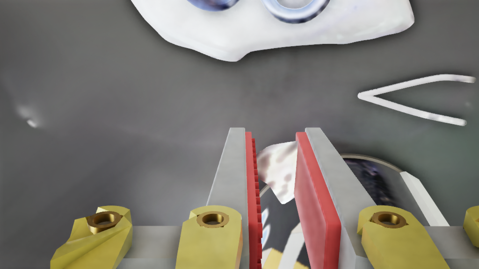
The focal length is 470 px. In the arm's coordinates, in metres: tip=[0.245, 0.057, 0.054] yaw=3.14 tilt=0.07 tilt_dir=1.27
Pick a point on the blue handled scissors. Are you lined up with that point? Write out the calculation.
Blue handled scissors: pixel (293, 15)
Spot straight below the gripper: (267, 90)
Offset right in the picture ≈ 0.007 m
Offset up in the picture ≈ 0.041 m
Picture right, in the arm's axes = (cos(yaw), sin(yaw)) = (cos(3.14), sin(3.14)) = (-1.000, 0.002)
Picture up, in the arm's axes = (-sin(yaw), cos(yaw)) = (-0.002, -1.000)
Move = offset right × picture right + offset up × picture up = 0.007 × (-1.000, 0.002) + 0.041 × (-0.002, -1.000) = (-0.007, -0.041) m
Goal = tip + move = (0.245, 0.057) + (-0.007, -0.041) = (0.238, 0.016) m
Length of the move = √((-0.007)² + (-0.041)²) = 0.042 m
Lined up (within 0.02 m)? 0.042 ≥ 0.02, so no
